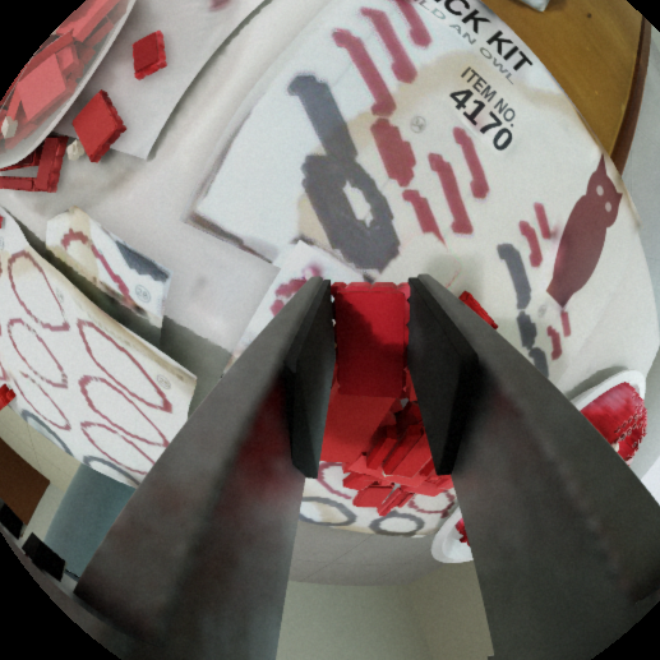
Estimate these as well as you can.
My fingers reach the white instruction sheet at (x=397, y=82) once I move 0.014 m to the right, 0.100 m up and 0.048 m forward.
